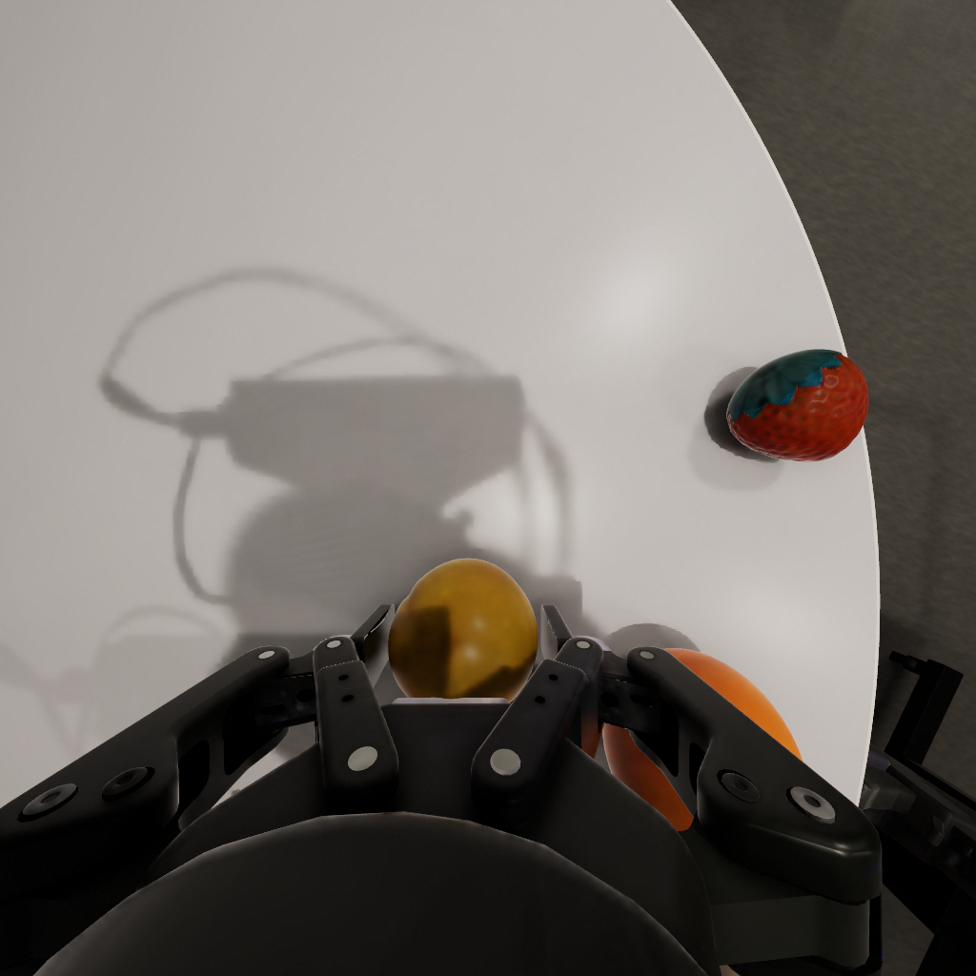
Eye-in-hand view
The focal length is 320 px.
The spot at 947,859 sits 20.2 cm from the camera.
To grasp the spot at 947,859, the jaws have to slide right.
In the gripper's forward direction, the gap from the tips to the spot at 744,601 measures 0.7 cm.
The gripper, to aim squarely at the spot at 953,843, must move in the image down.
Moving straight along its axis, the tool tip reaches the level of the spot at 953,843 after 4.0 cm.
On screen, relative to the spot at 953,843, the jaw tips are higher.
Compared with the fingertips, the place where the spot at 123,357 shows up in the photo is higher.
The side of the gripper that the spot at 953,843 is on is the right.
